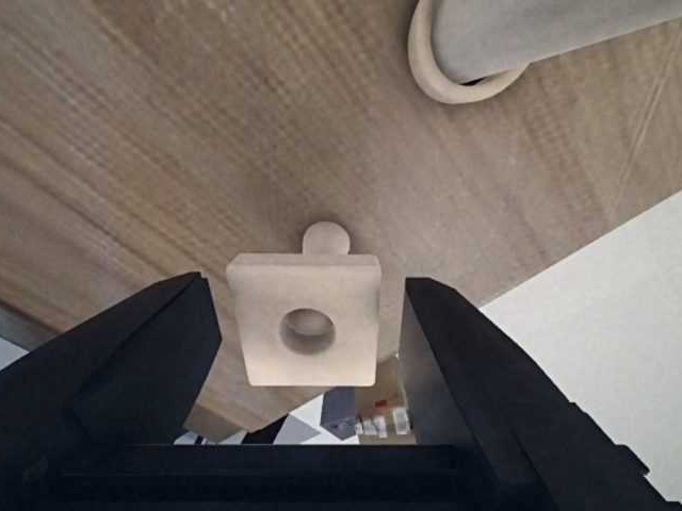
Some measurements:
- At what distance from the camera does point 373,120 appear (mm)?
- Somewhere near 108 mm.
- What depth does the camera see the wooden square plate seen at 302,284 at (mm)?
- Close to 72 mm.
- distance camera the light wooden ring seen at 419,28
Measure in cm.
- The light wooden ring seen at 419,28 sits about 8.1 cm away.
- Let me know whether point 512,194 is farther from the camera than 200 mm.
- no
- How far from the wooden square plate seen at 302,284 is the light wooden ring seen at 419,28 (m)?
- That's roughly 0.089 m.
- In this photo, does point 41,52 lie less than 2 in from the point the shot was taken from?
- no
